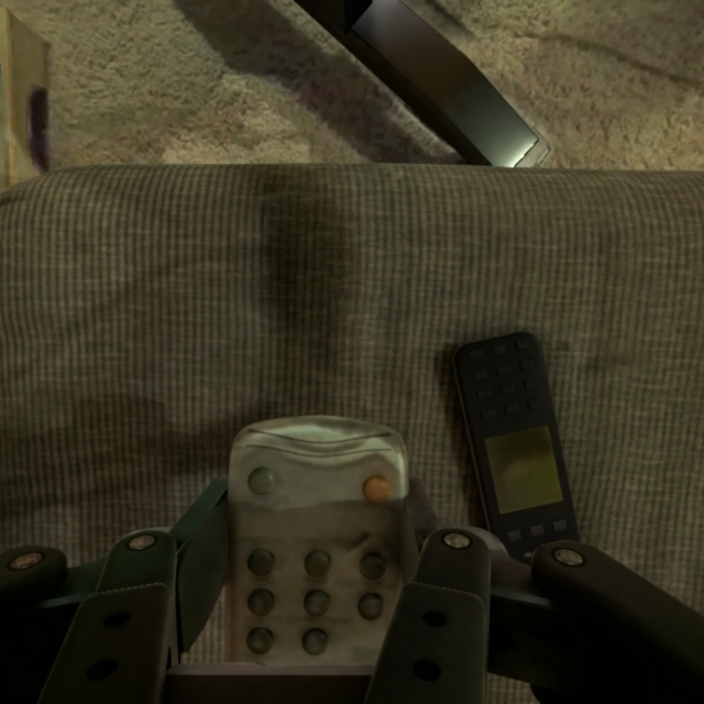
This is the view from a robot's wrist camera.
Input: Checking: how far is the surface at 430,47 from my camera right now?
Output: 559 millimetres
Input: The long black remote control near 515,482 — depth?
Output: 279 millimetres
Input: For this photo, is the surface at 570,693 or the surface at 622,542 closer to the camera?
Output: the surface at 570,693
Input: Estimate the distance that separates the long black remote control near 515,482 and the surface at 430,47.
Output: 524 millimetres
Input: Please tell me the depth of the surface at 118,517 as seen from the camera.
Output: 301 millimetres
